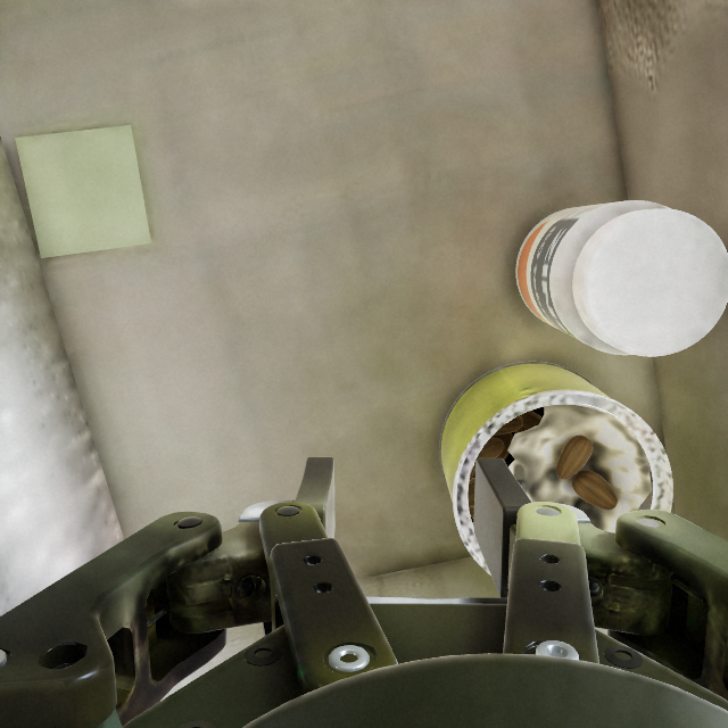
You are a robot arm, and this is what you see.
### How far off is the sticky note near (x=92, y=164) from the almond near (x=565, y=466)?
approx. 0.240 m

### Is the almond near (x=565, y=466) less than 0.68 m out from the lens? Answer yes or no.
yes

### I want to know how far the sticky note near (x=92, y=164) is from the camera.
approx. 0.304 m

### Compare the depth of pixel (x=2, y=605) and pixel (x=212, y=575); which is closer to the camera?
pixel (x=212, y=575)

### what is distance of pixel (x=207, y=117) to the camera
approx. 0.302 m

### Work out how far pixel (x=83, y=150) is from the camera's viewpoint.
approx. 0.303 m

